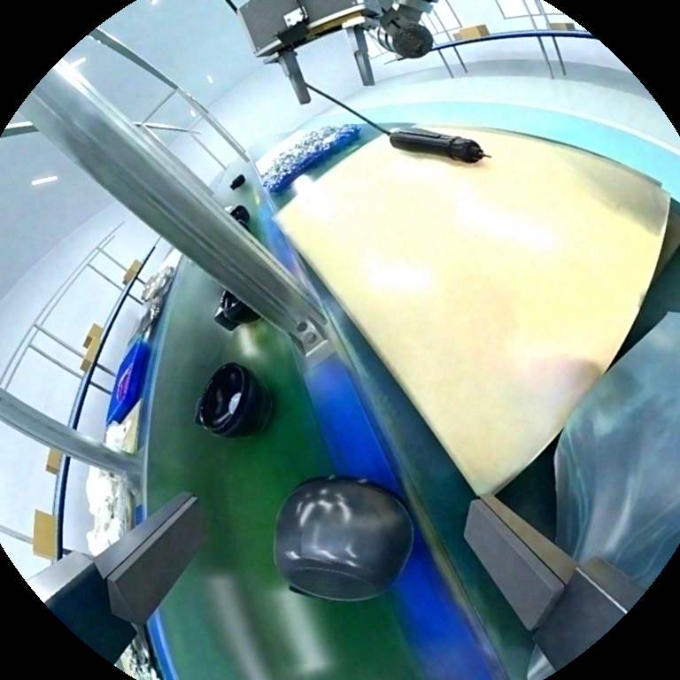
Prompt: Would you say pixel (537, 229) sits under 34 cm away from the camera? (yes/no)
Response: Yes

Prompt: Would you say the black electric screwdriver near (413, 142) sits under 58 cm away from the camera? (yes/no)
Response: Yes

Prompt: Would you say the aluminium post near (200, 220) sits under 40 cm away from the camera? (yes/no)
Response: Yes

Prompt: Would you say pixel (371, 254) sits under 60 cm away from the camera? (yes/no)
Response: Yes

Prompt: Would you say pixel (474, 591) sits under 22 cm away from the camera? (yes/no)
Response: Yes

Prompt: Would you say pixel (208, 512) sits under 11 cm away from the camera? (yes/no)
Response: No

